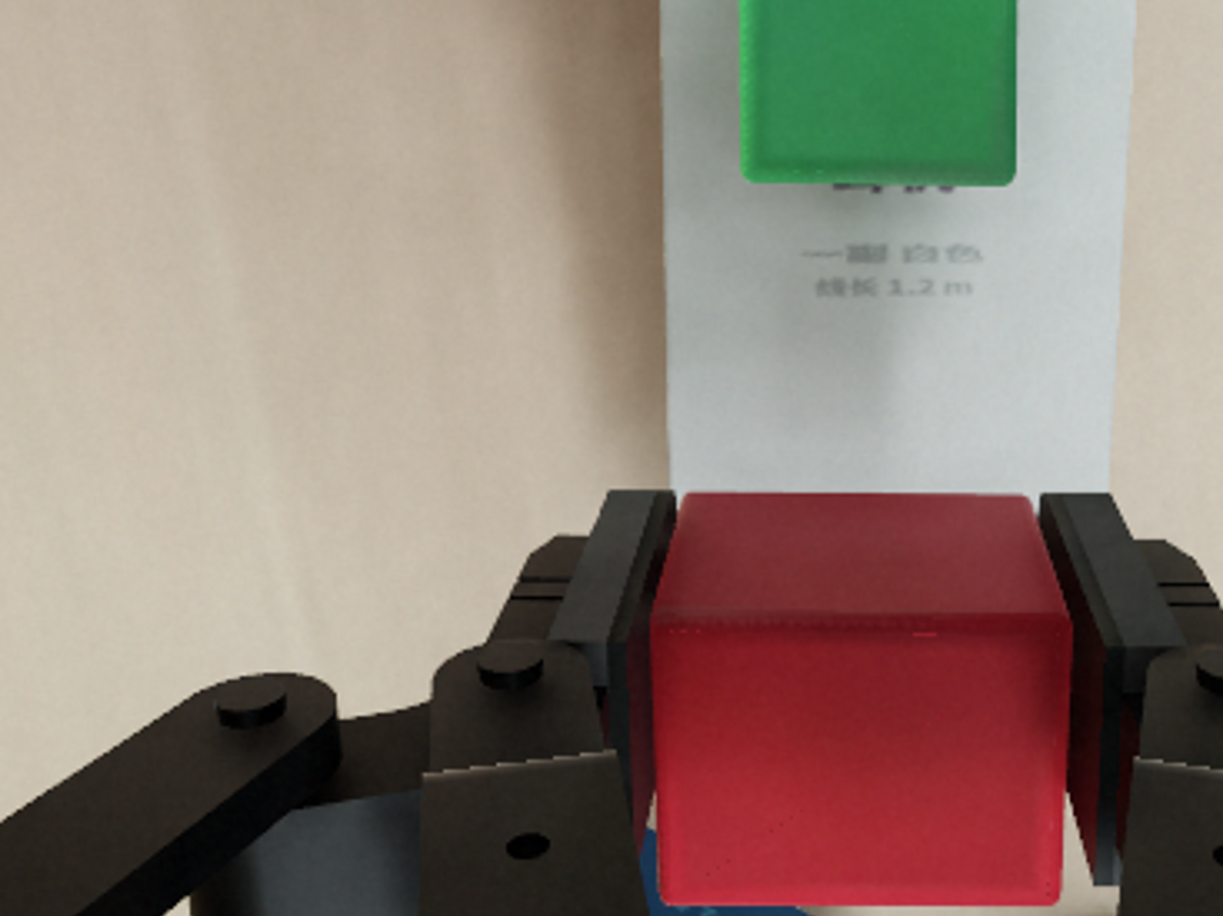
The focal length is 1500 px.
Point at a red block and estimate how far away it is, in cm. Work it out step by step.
Location: (848, 631)
Opposite edges: (653, 697), (1069, 697)
Span in the image = 1069 - 653 = 416 px
True span ≈ 3.8 cm
Distance = focal length * true span / span in the image = 1500 * 3.8 / 416 = 13.7 cm
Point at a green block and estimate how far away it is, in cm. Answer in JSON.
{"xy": [828, 84], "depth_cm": 15.1}
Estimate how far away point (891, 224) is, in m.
0.194
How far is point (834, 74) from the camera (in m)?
0.151
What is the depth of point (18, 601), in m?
0.342
